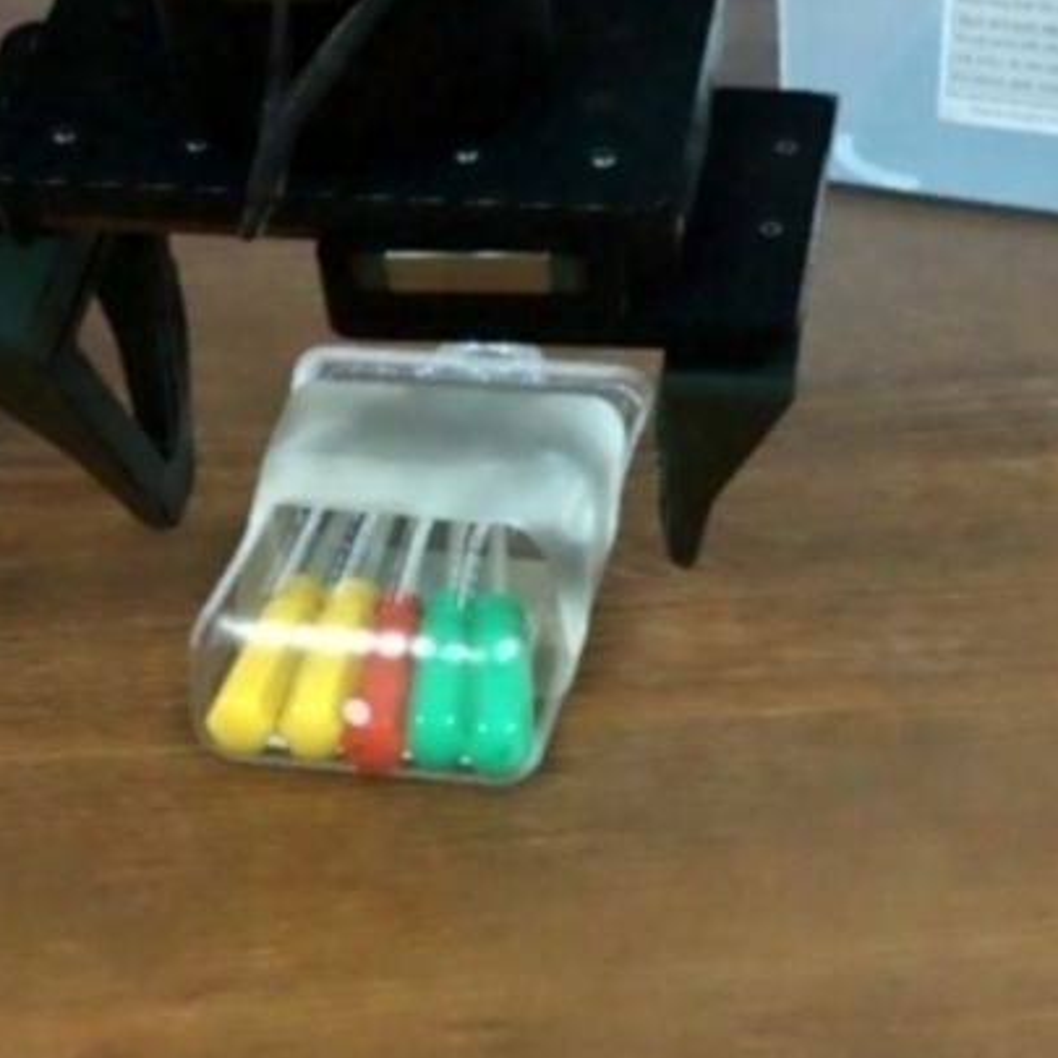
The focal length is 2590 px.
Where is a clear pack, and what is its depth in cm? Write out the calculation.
Location: (481, 466)
Edges: (251, 514), (590, 607)
Size in pixels = sqrt((590 - 251)**2 + (607 - 514)**2) = 352 px
Physical size ~ 6.2 cm
Depth = focal length * physical size / size in pixels = 2590 * 6.2 / 352 = 45.6 cm
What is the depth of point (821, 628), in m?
0.48
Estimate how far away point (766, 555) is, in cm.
50.6
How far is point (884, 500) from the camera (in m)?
0.53
